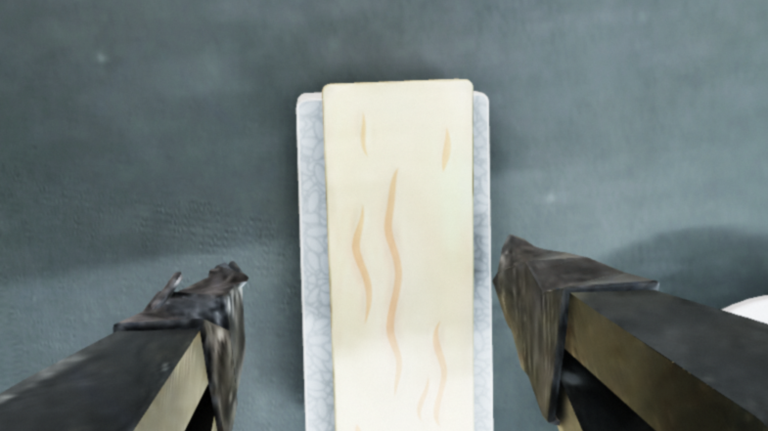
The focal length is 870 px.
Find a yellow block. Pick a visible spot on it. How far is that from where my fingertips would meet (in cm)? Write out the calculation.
Where the fingertips would meet: pixel (368, 270), depth ≈ 15.0 cm
Yellow block: pixel (369, 148), depth ≈ 14.7 cm
Ahead = object depth - fingertip depth = 14.7 - 15.0 = -0.3 cm
Right of the fingertips ≈ 0.0 cm
Down from the fingertips ≈ -2.1 cm
Straight-line distance = sqrt(ahead^2 + right^2 + down^2) = sqrt((-0.3)^2 + 0.0^2 + (-2.1)^2) = 2.1 cm
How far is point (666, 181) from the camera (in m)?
0.182
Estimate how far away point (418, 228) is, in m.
0.149
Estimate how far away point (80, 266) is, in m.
0.182
